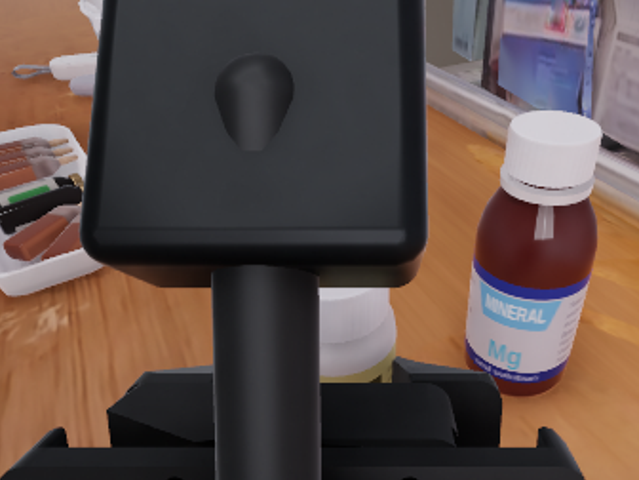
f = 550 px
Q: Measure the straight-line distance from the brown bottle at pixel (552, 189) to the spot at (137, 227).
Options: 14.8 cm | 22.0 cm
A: 14.8 cm
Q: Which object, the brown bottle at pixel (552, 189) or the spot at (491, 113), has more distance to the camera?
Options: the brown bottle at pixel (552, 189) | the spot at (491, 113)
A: the spot at (491, 113)
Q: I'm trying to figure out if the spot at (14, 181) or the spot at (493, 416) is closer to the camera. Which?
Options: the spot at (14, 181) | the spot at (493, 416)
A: the spot at (493, 416)
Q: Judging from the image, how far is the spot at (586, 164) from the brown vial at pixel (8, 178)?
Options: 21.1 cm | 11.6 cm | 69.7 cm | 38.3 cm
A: 38.3 cm
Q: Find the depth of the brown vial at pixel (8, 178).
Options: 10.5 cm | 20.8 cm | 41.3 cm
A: 41.3 cm
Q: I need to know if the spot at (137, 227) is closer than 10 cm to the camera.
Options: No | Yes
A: Yes
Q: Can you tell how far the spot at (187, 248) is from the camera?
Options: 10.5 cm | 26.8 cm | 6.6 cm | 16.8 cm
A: 6.6 cm
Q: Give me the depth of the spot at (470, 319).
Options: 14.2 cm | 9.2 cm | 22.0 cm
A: 22.0 cm
